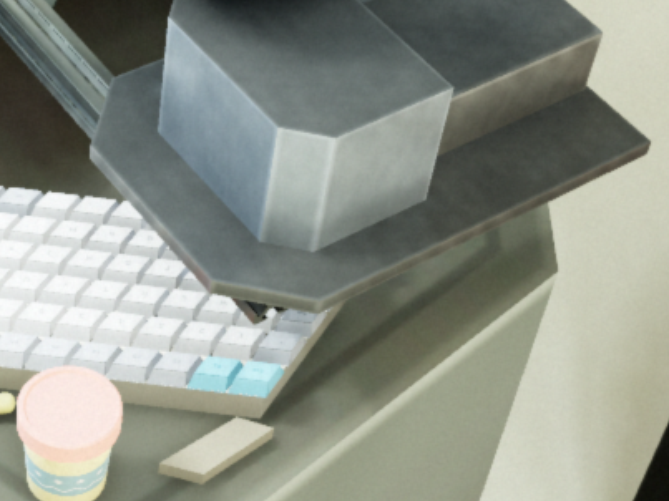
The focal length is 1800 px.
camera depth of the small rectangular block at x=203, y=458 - 82 cm.
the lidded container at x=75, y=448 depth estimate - 76 cm.
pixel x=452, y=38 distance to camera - 79 cm.
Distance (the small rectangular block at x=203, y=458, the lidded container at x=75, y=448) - 8 cm.
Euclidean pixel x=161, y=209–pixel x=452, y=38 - 15 cm.
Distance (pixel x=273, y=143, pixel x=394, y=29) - 12 cm.
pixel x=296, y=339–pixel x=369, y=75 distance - 17 cm.
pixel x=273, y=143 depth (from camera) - 70 cm.
